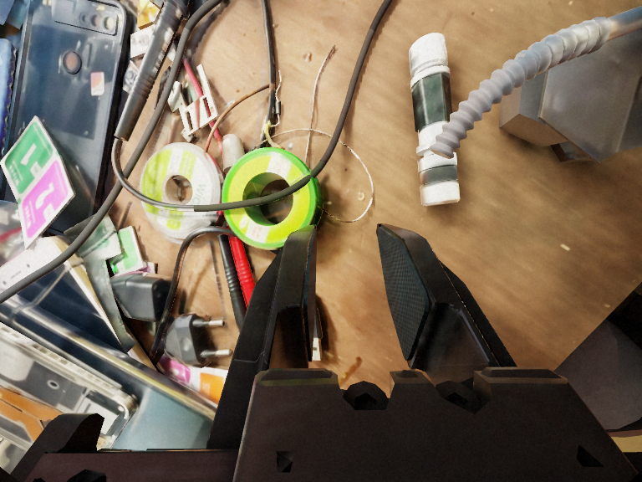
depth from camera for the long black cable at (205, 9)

Somewhere near 133 mm.

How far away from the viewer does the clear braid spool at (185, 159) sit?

It's 139 mm away.

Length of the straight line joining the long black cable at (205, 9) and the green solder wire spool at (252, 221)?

Straight line: 117 mm.

